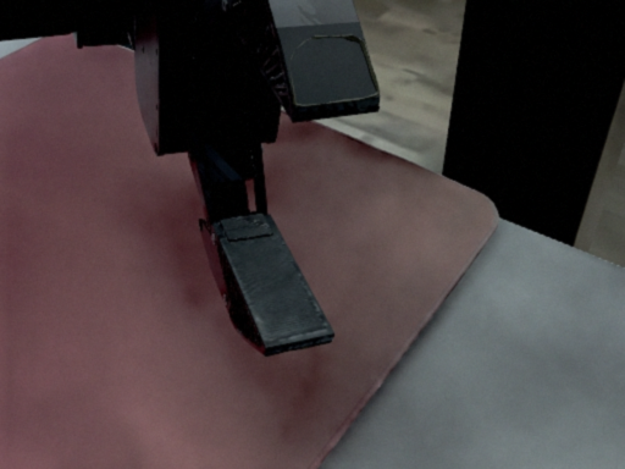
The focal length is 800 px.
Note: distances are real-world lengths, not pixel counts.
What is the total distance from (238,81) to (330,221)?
18.7 cm

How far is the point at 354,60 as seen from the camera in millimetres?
222

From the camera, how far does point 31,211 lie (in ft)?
1.71

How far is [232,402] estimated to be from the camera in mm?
413

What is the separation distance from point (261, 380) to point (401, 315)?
0.294ft

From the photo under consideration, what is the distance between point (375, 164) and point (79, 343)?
0.768ft

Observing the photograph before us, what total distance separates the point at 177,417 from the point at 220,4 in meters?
0.22

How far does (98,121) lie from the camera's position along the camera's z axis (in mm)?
598

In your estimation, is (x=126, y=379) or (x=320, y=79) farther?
(x=126, y=379)

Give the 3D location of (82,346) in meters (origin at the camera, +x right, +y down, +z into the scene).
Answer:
(-0.127, 0.061, 0.440)

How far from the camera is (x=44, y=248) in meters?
0.50

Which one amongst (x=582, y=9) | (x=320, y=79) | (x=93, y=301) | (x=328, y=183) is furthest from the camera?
(x=582, y=9)

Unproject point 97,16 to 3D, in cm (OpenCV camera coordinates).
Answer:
(-9.5, -9.6, 35.1)

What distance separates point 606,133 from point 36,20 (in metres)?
0.53

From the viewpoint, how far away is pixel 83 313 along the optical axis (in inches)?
18.02

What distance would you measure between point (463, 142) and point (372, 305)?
370 millimetres

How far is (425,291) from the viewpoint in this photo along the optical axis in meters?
0.47

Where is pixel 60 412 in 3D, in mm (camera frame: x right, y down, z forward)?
(-129, 91, 408)

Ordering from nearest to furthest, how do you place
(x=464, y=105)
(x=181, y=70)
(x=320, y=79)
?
1. (x=320, y=79)
2. (x=181, y=70)
3. (x=464, y=105)

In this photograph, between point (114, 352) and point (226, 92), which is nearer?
point (226, 92)

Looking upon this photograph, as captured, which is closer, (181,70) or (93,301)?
(181,70)

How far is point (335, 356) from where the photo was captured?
43.5cm

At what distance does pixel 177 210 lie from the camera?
52.3 centimetres
